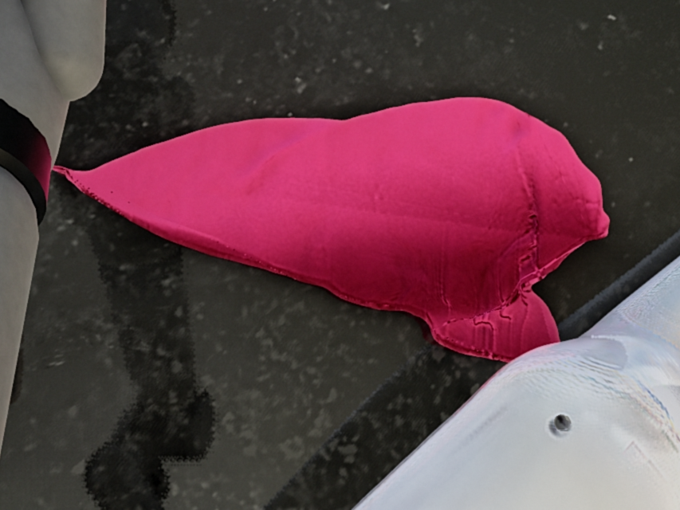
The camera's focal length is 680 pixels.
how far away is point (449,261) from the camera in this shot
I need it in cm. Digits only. 39.6
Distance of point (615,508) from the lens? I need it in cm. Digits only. 28.0
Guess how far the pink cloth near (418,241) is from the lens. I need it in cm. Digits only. 39.8
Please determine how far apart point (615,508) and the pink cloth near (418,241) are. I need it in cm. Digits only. 17.8
